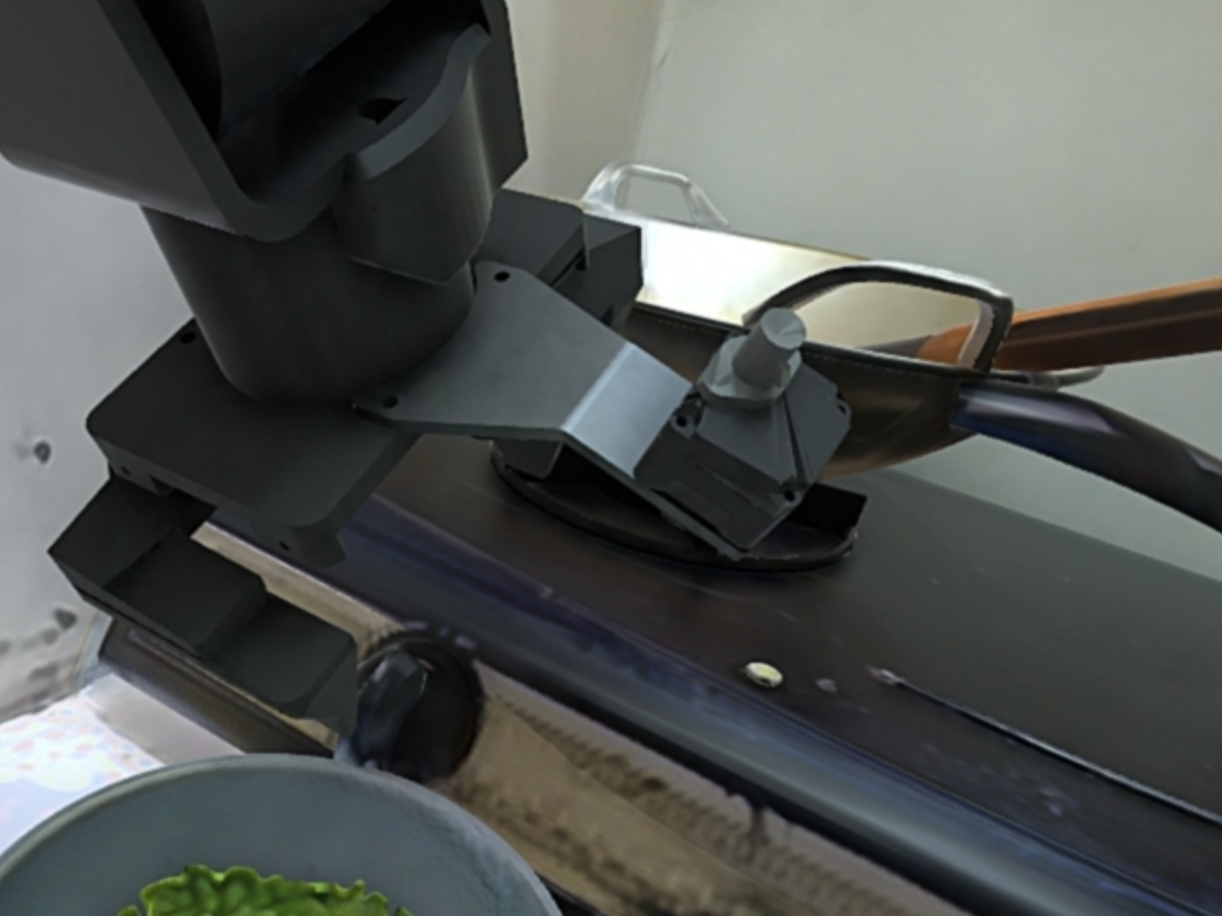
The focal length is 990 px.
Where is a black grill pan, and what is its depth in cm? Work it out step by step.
Location: (1170, 471)
Edges: (1094, 474), (1119, 410)
Span in pixels = √((1119 - 1094)² + (474 - 410)²) = 69 px
Physical span ≈ 2.2 cm
Depth = focal length · physical span / span in pixels = 990 · 2.2 / 69 = 31.6 cm
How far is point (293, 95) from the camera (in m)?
0.167
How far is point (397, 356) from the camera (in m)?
0.189
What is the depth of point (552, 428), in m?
0.177
